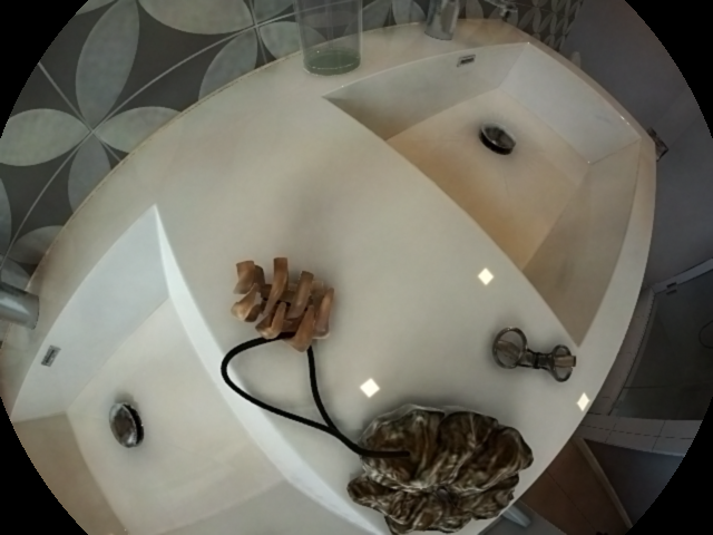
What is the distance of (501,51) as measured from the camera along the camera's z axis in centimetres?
32.8

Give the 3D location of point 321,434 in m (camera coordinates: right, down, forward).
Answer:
(-0.021, 0.099, 0.132)

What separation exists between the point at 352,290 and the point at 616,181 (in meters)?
0.458

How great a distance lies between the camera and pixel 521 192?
33.6 centimetres

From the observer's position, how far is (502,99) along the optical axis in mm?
421

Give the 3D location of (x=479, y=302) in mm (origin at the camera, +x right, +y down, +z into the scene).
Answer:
(81, 23, 157)

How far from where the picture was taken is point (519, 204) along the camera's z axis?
32.8 cm

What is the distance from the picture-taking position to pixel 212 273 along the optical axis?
0.165m

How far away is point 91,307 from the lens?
0.613 feet

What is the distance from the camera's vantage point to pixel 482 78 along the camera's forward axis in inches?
14.73

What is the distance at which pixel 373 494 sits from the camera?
4.11 inches

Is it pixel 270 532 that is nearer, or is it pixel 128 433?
pixel 270 532

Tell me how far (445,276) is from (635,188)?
357 millimetres

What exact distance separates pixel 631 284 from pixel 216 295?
37.2 centimetres

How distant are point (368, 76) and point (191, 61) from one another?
207 mm

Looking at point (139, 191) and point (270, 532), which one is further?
point (139, 191)

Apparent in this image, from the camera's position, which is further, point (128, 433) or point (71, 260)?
point (128, 433)
